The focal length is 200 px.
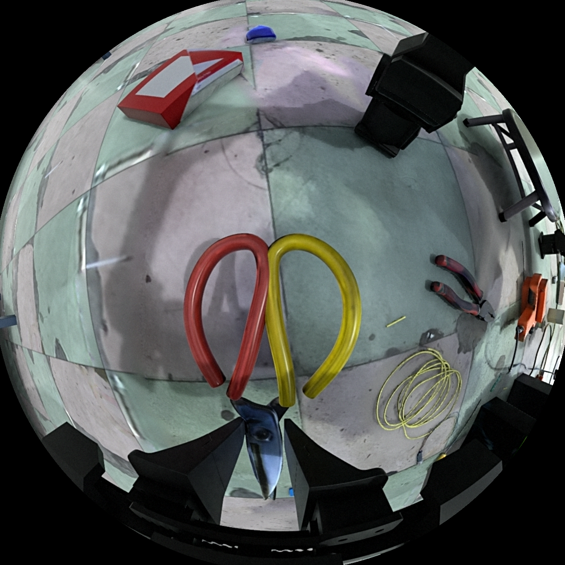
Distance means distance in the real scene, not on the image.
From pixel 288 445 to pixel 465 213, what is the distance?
0.361 m

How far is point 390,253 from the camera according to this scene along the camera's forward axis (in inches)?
8.07

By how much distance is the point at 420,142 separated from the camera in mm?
199

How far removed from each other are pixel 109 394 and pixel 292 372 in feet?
1.160

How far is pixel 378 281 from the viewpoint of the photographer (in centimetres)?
20.5

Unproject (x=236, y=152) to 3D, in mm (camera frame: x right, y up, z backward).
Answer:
(-56, 156, -200)

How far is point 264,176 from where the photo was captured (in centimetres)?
20.2

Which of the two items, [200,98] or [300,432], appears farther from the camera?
[200,98]

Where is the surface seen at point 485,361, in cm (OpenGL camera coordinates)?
(38.2, -14.8, -21.2)

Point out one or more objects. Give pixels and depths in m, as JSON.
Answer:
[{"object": "snips", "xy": [265, 292], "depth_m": 0.103}]

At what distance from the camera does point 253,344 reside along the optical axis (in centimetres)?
10.1

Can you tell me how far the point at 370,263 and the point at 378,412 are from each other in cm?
20.2

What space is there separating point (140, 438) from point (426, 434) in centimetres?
50.7

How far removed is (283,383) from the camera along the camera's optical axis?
0.323 ft

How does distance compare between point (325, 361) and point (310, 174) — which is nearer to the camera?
point (325, 361)

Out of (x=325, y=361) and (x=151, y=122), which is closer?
(x=325, y=361)

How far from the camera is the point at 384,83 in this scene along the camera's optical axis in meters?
0.089

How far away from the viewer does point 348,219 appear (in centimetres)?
20.4
